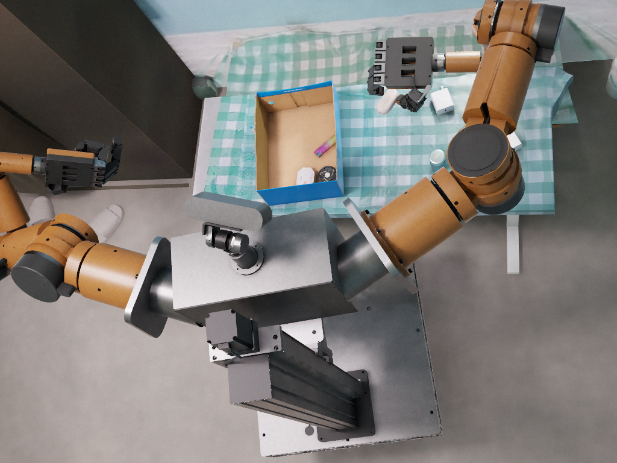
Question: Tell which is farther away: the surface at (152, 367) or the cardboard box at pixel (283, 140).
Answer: surface at (152, 367)

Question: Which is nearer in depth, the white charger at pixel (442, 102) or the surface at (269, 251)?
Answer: surface at (269, 251)

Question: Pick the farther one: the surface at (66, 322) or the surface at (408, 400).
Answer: surface at (66, 322)

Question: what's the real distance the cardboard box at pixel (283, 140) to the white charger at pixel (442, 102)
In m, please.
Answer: 0.48

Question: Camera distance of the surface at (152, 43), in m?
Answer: 2.62

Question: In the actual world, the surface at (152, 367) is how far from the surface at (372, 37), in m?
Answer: 1.49

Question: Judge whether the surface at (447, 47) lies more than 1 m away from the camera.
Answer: yep

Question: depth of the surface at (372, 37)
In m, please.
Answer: 2.50

